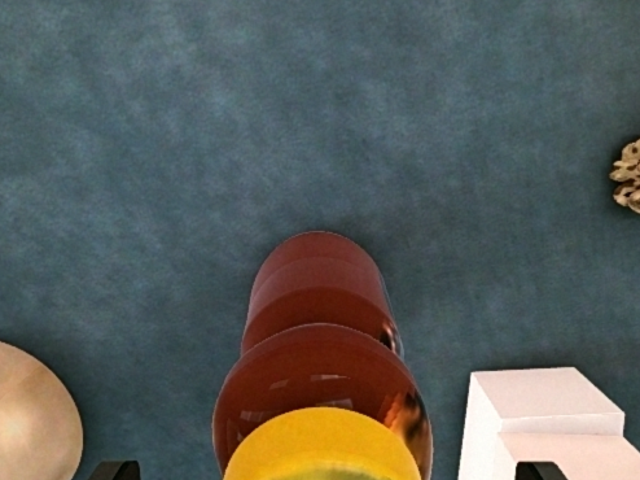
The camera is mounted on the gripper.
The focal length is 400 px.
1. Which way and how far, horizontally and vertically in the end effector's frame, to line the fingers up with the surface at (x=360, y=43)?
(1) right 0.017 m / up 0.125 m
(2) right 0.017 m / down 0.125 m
(1)
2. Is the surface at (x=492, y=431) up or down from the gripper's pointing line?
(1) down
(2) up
(1)
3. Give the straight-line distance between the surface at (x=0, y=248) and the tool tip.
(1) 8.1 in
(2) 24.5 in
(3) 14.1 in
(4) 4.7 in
(1)
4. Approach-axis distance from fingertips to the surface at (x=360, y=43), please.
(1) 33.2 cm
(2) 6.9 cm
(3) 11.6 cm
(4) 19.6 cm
(3)
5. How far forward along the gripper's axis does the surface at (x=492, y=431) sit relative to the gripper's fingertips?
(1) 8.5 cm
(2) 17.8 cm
(1)
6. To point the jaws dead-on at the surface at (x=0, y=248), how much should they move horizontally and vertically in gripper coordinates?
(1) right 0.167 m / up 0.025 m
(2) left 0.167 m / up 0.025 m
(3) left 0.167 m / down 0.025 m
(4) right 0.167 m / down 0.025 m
(2)
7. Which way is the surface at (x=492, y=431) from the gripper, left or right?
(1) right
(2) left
(1)
